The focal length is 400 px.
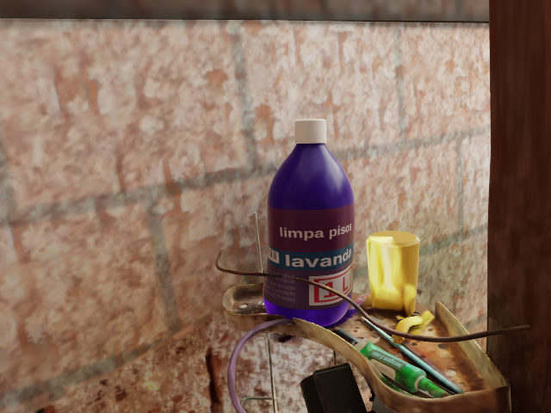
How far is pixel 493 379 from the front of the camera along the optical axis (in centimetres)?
34.1

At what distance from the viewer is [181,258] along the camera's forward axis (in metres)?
0.521

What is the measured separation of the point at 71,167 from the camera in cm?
44.9

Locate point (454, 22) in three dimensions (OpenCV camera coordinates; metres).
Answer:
(0.320, -0.330, 0.718)

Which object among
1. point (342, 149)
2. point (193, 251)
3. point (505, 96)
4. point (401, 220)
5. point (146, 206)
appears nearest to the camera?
point (505, 96)

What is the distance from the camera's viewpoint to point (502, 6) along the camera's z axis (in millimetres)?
295

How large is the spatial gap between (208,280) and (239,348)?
166 millimetres

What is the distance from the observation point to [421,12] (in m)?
0.664

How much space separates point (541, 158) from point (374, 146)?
14.81 inches

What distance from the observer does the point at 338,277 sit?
0.440m

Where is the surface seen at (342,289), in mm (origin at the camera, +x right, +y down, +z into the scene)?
(75, 93, 447)

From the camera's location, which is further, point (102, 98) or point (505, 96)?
point (102, 98)

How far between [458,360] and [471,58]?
0.591 metres

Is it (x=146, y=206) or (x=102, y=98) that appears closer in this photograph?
(x=102, y=98)

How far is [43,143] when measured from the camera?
434 millimetres

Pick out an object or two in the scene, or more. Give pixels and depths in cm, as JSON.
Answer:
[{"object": "yellow curved handle", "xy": [401, 324], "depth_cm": 44.0}, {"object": "yellow container", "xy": [387, 268], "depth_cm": 45.8}, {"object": "green tube", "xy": [413, 384], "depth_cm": 34.1}, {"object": "thin pale teal rod", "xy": [425, 366], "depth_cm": 37.5}]

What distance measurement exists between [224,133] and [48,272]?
0.266 m

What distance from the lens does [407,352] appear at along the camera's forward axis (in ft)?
1.309
